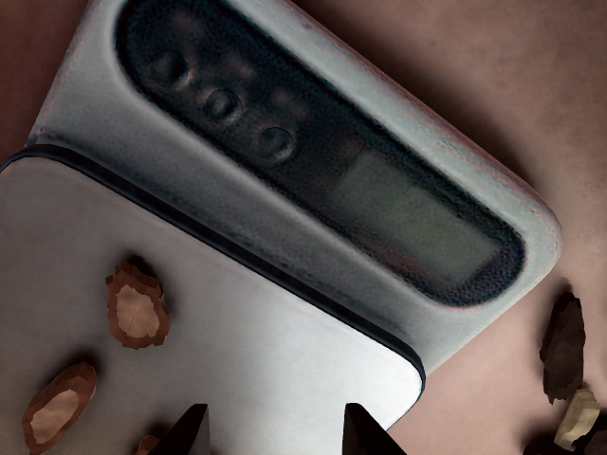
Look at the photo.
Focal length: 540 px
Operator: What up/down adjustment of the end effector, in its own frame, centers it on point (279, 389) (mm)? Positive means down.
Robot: 22
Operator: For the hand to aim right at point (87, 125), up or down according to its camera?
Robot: up
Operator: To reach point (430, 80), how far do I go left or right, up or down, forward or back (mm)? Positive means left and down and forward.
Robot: (-41, -62, 57)
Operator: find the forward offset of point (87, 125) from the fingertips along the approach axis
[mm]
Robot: 49
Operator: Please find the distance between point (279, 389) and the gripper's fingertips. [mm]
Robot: 45
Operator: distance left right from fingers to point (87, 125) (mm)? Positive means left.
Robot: 46
